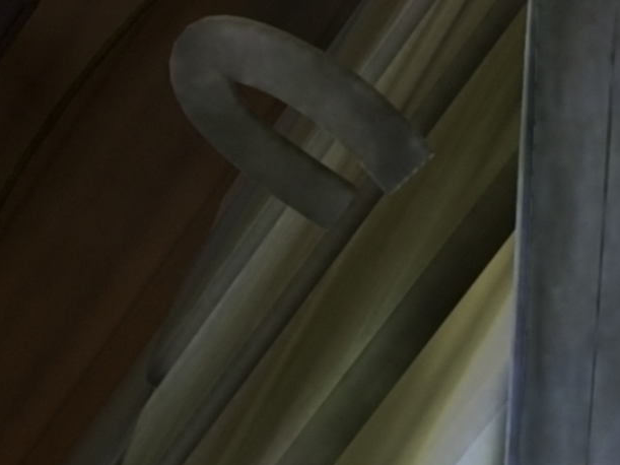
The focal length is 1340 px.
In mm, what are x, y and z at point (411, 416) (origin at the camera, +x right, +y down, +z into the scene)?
(18, 32, 235)

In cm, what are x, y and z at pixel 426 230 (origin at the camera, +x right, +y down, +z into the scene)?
(2.8, 0.0, 32.3)

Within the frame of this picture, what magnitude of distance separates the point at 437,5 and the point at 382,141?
1.175 ft

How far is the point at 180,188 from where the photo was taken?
45.04 inches

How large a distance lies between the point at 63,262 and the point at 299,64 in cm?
100.2

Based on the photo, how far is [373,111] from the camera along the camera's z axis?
18.3 centimetres

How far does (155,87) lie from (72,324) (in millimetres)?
223

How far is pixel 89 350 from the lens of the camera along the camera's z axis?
1178 millimetres

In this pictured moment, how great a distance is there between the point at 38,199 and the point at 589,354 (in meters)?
0.995

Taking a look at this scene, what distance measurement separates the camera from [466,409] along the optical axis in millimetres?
212

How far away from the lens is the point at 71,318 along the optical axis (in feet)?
3.843

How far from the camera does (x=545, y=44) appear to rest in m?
0.179

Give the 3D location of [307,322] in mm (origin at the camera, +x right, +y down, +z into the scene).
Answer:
(-1, 26, 390)

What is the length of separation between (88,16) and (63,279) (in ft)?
0.749

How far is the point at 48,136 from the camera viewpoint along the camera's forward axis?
44.68 inches

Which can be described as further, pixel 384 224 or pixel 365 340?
pixel 384 224

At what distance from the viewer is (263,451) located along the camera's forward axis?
1.091ft

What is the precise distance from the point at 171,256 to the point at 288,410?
83.0cm

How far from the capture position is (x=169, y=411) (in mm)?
496

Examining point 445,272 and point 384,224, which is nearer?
point 445,272
